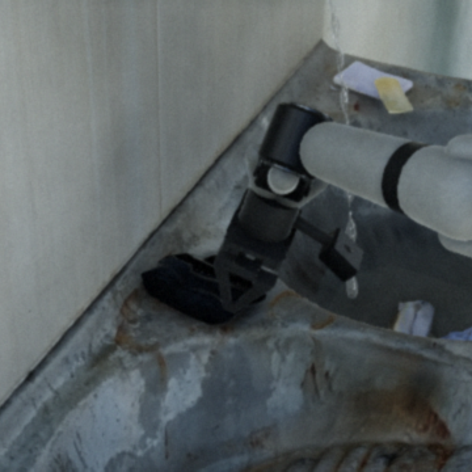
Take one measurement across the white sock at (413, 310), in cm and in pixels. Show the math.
Actual size ~ 4.6 cm
Edge pixels: (398, 303), (427, 317)
Size in pixels = sqrt((427 - 398)**2 + (317 - 303)**2) = 32 px
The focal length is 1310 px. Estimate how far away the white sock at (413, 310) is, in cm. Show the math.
Distance = focal length * actual size / size in pixels = 1310 * 4.6 / 32 = 188.3 cm
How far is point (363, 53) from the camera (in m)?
2.263
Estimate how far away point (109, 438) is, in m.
1.441
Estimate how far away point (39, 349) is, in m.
1.386
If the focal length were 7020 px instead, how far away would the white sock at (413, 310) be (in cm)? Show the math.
Distance = focal length * actual size / size in pixels = 7020 * 4.6 / 32 = 1009.1 cm
